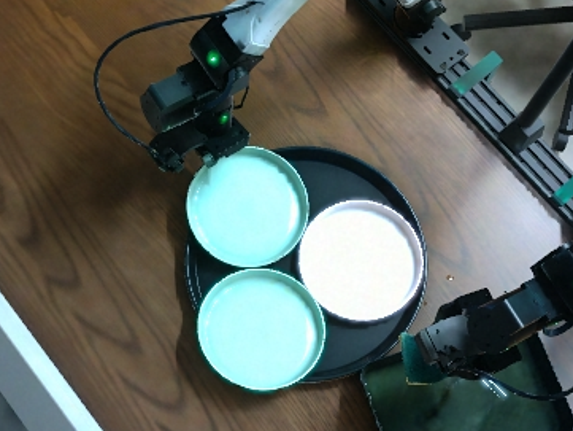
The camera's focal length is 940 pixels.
sensor-to-pale pink plate @ [373, 239] distance (m):
1.4
viewer distance to point [38, 88] (m):
1.5
depth reading for point [62, 302] (m):
1.4
point [307, 19] depth (m):
1.6
lens-to-pale mint-green plate @ [256, 309] distance (m):
1.4
point [383, 266] depth from viewpoint (m):
1.4
depth reading for point [142, 8] (m):
1.6
